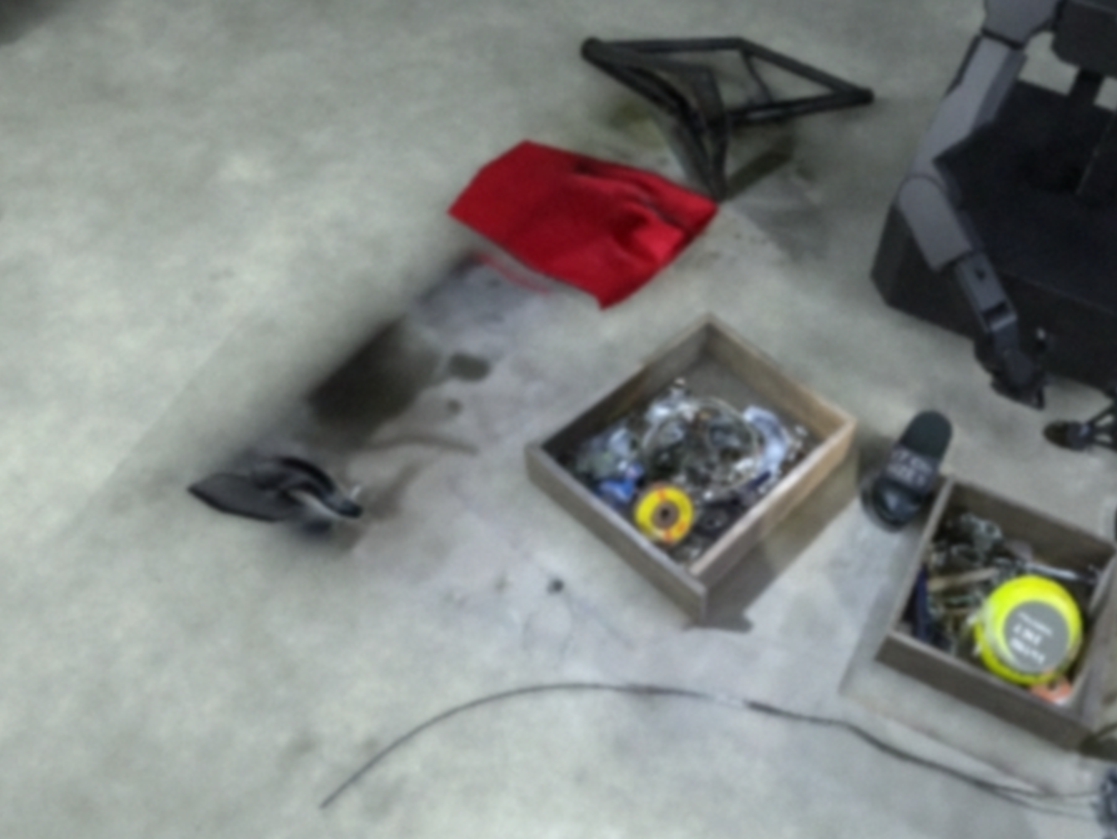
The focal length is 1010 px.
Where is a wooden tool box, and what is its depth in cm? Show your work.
Pixel: (895, 654)
Edges: (909, 570), (1109, 653)
Size in the image = sqrt((1109 - 909)**2 + (653 - 570)**2) = 217 px
Actual size ~ 33.4 cm
Depth = focal length * actual size / size in the image = 1010 * 33.4 / 217 = 155.5 cm
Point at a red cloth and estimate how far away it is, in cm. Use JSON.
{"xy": [552, 216], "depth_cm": 219.5}
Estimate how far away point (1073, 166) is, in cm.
210.0
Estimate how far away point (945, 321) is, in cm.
206.5
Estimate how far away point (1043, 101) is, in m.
2.229
